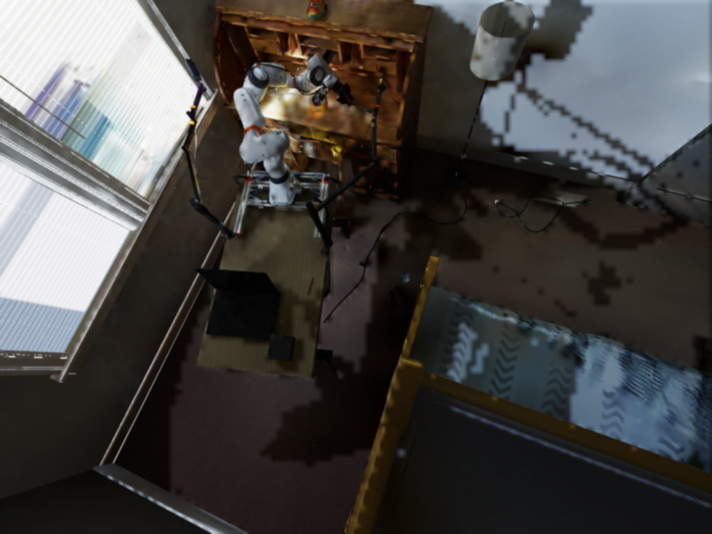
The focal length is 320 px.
[INFO] range to the laptop at [243, 302]: 1.7 m.
[INFO] the brown wooden furniture at [290, 30] to pixel [392, 202] dist: 1.3 m.
[INFO] distant one of the brown wooden furniture at [290, 30], pixel [589, 249]: Pixel [589, 249].
[INFO] more distant: pixel [411, 440] or pixel [458, 281]: Pixel [458, 281].
[INFO] pixel [589, 249] / the laptop at [243, 302] distance: 2.4 m.
[INFO] viewer distance to pixel [229, 322]: 1.7 m.
